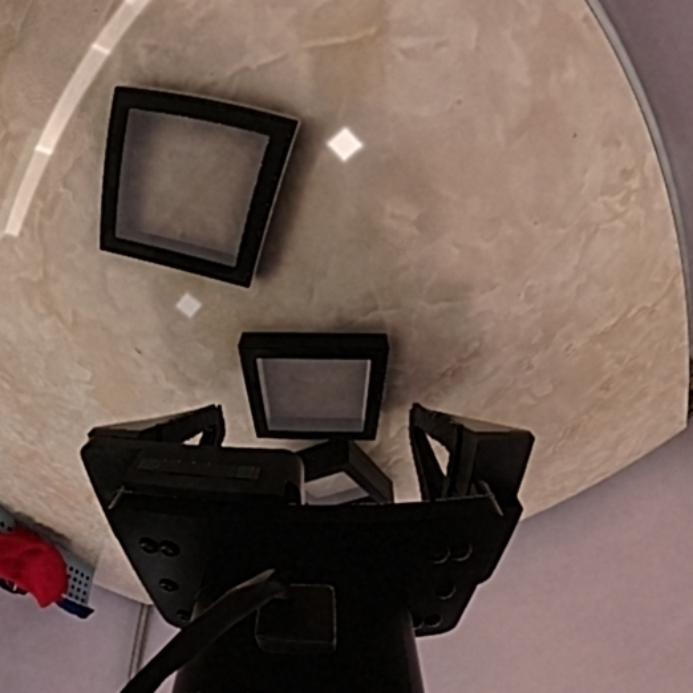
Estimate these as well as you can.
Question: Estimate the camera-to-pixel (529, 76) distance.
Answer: Close to 104 mm.

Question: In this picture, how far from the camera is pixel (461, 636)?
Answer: It's roughly 320 mm from the lens.

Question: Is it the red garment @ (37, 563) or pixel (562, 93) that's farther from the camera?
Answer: The red garment @ (37, 563) is farther.

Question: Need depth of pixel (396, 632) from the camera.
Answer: It's about 61 mm away.

